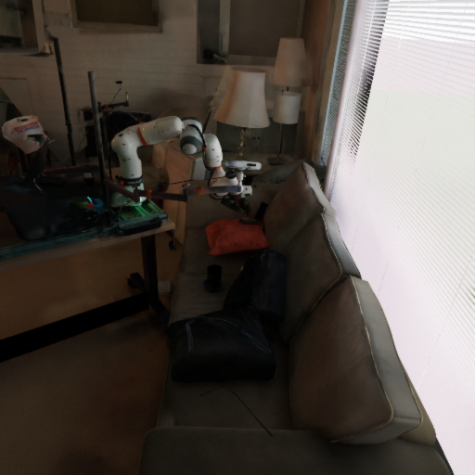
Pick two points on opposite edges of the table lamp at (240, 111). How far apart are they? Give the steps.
Physical size ≈ 42.5 cm
Endpoints: (220, 104), (270, 122)
Apparent size = √((270 - 220)² + (122 - 104)²) = 53 px
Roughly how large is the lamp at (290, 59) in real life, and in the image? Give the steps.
Physical size ≈ 39.7 cm
Endpoints: (290, 37), (290, 86)
Apparent size = 86 - 37 = 49 px
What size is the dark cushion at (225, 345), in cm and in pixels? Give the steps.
Physical size ≈ 41.5 cm
Endpoints: (170, 352), (268, 341)
Apparent size = √((268 - 170)² + (352 - 341)²) = 99 px
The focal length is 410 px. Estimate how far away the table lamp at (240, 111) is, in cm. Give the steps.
Distance from the camera = focal length × physical size / apparent size = 410 × 42.5 / 53 = 328.8 cm
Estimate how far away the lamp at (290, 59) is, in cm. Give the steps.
Distance from the camera = focal length × physical size / apparent size = 410 × 39.7 / 49 = 332.2 cm
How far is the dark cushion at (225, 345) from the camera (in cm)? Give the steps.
Distance from the camera = focal length × physical size / apparent size = 410 × 41.5 / 99 = 171.9 cm
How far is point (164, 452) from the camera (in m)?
1.186
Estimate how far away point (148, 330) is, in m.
2.538
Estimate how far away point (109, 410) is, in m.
2.041
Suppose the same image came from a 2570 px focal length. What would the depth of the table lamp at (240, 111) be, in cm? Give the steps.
Distance from the camera = focal length × physical size / apparent size = 2570 × 42.5 / 53 = 2060.8 cm
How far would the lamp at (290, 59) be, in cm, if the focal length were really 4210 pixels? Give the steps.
Distance from the camera = focal length × physical size / apparent size = 4210 × 39.7 / 49 = 3411.0 cm
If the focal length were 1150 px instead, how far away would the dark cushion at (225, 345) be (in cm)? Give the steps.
Distance from the camera = focal length × physical size / apparent size = 1150 × 41.5 / 99 = 482.1 cm
